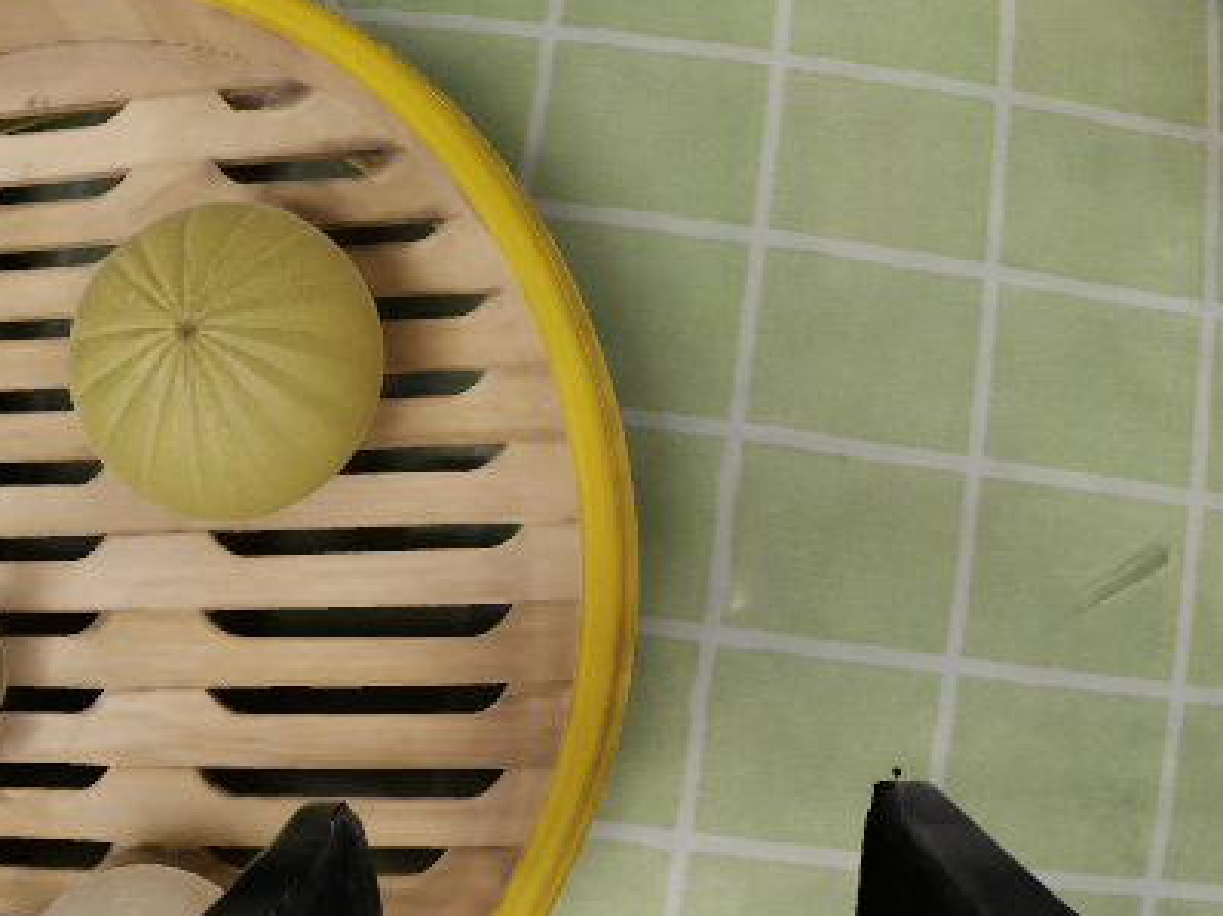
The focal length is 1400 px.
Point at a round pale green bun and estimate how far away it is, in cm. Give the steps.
Location: (280, 353)
Edge pixels: (225, 202), (225, 520)
Apparent span = 520 - 202 = 318 px
True span: about 5.1 cm
Distance = focal length * true span / apparent span = 1400 * 5.1 / 318 = 22.5 cm
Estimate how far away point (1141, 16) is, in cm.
27.5
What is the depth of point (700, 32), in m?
0.275
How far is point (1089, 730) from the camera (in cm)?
26.4
